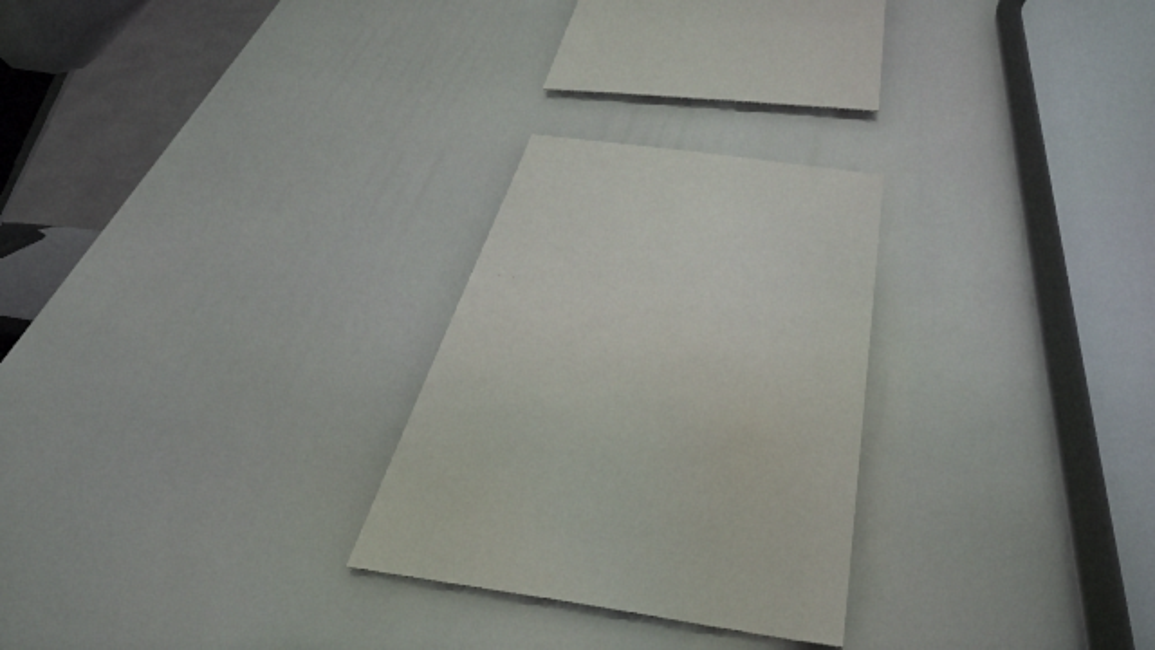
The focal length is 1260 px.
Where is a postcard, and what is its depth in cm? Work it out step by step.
Position in the image: (603, 297)
Edge pixels: (438, 350), (864, 411)
Apparent size = √((864 − 438)² + (411 − 350)²) = 430 px
Real size ≈ 9.3 cm
Depth = focal length × real size ÷ apparent size = 1260 × 9.3 ÷ 430 = 27.3 cm
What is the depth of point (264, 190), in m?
0.33
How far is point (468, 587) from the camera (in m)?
0.24
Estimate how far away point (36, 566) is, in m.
0.24
